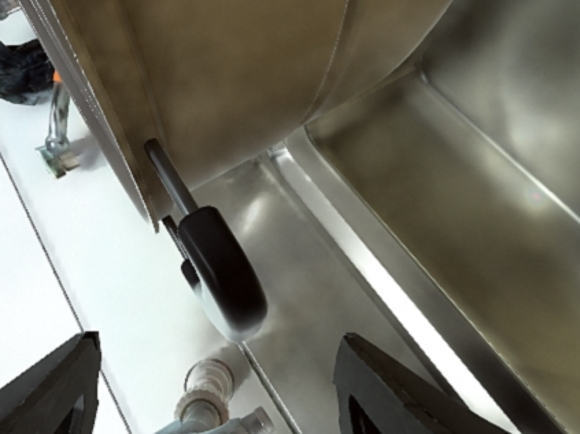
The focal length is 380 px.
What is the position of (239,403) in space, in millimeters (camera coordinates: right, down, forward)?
(-55, 186, 385)

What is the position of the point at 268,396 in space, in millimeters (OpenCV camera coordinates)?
(-28, 180, 393)

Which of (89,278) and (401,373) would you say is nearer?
(401,373)

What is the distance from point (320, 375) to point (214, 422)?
0.146 metres

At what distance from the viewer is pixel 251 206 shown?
0.425 m

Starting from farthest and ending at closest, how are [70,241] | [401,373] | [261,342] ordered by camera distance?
[70,241] > [261,342] > [401,373]

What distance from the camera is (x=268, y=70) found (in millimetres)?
110

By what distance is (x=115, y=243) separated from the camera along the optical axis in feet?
1.377

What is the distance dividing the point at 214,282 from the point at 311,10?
0.075 m

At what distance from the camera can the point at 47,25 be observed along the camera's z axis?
10.64 inches

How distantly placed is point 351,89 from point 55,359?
5.86 inches

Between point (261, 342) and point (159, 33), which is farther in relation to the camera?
point (261, 342)

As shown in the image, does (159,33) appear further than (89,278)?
No

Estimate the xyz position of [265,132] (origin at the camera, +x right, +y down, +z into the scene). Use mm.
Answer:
(-11, -31, 143)

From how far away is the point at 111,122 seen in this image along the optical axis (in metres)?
0.075

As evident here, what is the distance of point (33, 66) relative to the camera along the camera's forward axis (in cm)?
44.9

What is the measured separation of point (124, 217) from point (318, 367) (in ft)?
0.888

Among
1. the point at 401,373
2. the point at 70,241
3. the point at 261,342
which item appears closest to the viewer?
the point at 401,373

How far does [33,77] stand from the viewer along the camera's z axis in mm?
444

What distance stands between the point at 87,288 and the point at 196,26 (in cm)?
39.4

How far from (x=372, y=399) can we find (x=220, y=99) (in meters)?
0.080

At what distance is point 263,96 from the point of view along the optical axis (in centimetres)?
11.9

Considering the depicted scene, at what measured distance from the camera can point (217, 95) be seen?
0.340 feet
